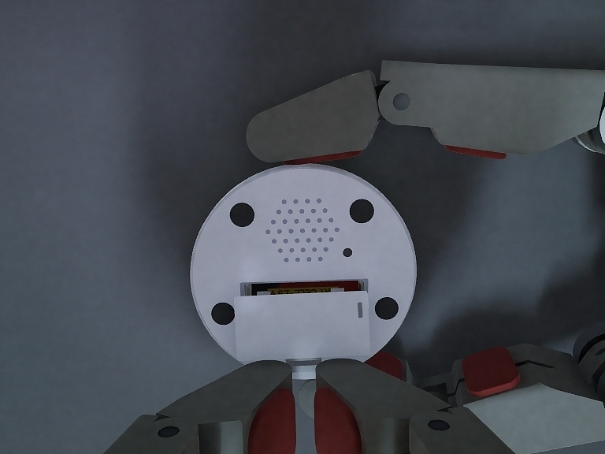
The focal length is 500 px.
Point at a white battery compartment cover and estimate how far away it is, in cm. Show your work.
Pixel: (338, 317)
Edges: (235, 333), (369, 327)
Size in the image = √((369 - 235)² + (333 - 327)²) = 134 px
Real size ≈ 5.0 cm
Depth = focal length × real size / size in the image = 500 × 5.0 / 134 = 18.7 cm
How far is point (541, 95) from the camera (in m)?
0.17
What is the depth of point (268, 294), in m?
0.19
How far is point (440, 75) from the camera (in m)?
0.17
